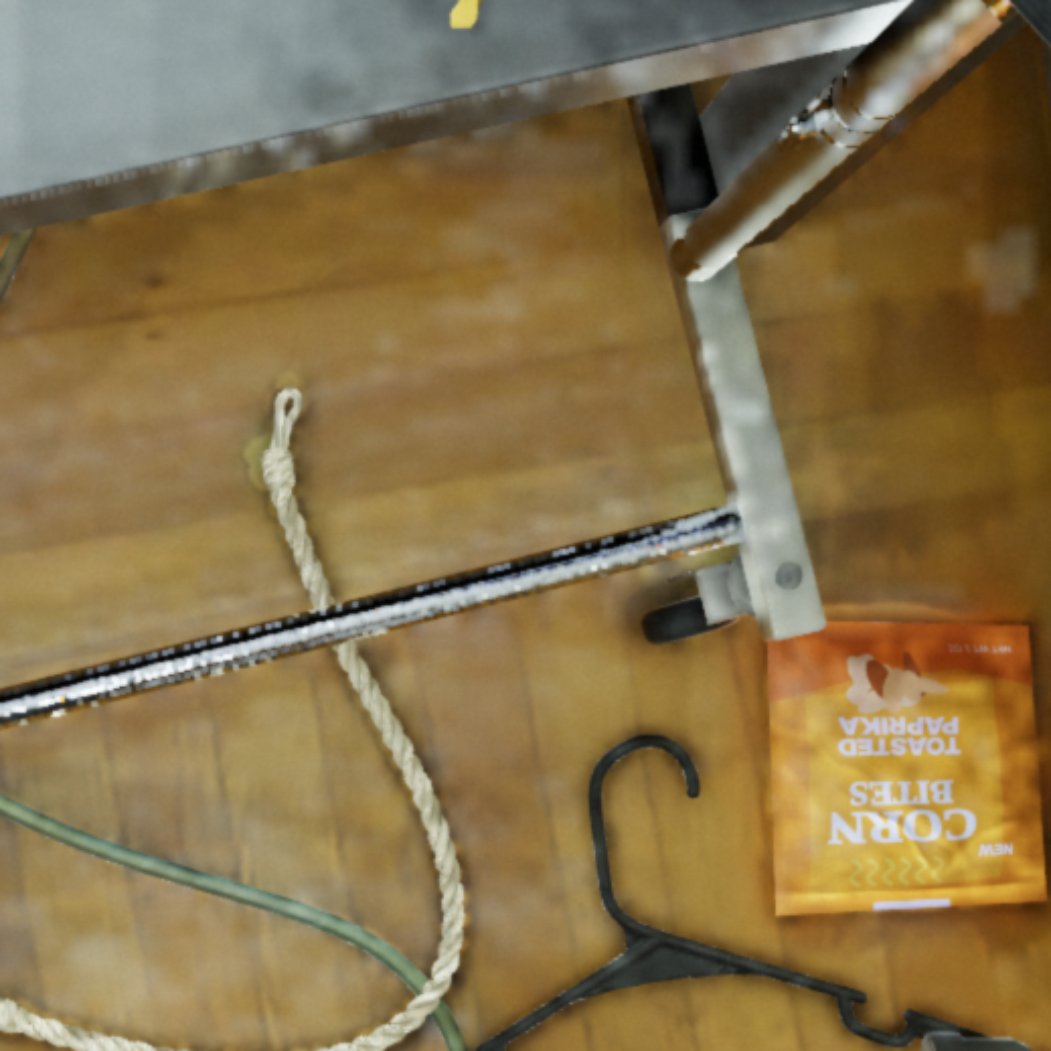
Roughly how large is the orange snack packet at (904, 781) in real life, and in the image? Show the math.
True span ≈ 14.4 cm
Endpoints: (896, 624), (911, 909)
Span in pixels = √((911 - 896)² + (909 - 624)²) = 285 px
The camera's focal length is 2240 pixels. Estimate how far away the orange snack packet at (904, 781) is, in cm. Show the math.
Depth = focal length · true span / span in pixels = 2240 · 14.4 / 285 = 113.2 cm
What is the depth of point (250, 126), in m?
0.67
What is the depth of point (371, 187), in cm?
112.8
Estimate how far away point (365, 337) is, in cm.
112.5
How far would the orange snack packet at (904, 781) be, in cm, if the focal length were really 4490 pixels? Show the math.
Depth = focal length · true span / span in pixels = 4490 · 14.4 / 285 = 226.9 cm
